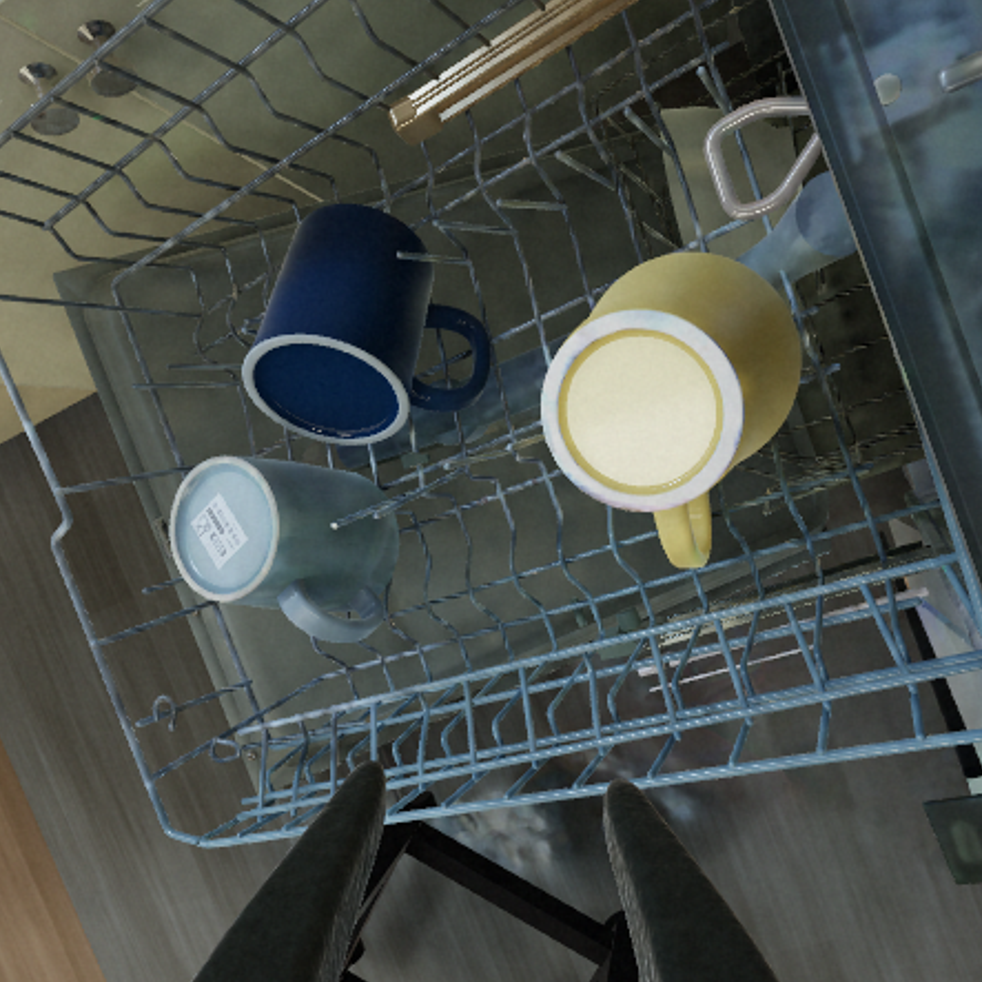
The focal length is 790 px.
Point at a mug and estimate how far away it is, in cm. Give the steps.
Pixel: (284, 559)
Endpoints: (170, 520), (394, 568)
Apparent span = √((394 - 170)² + (568 - 520)²) = 229 px
Actual span ≈ 12.1 cm
Depth = focal length × actual span / apparent span = 790 × 12.1 / 229 = 41.7 cm
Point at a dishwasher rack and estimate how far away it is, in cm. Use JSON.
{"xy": [821, 233], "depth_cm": 33.4}
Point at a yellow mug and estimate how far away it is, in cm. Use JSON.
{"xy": [730, 353], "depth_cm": 28.8}
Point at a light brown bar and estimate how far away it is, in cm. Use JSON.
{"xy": [506, 58], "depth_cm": 39.8}
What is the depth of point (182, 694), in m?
1.238
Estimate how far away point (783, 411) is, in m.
0.367
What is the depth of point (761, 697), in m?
0.331
